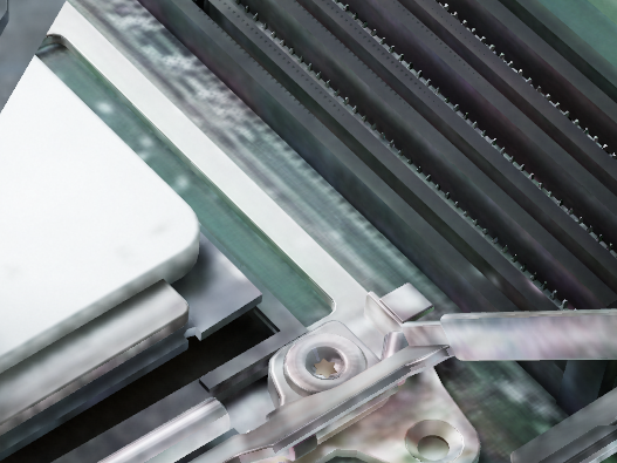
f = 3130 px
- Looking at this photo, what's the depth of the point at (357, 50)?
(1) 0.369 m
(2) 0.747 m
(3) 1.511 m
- 1
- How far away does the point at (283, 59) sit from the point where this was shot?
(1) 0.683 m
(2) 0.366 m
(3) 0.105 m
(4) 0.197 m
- 2
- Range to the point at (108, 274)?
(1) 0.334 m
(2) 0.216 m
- 1
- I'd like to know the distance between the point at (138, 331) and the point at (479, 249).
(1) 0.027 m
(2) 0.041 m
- 2
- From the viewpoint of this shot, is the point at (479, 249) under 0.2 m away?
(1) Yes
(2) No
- 2
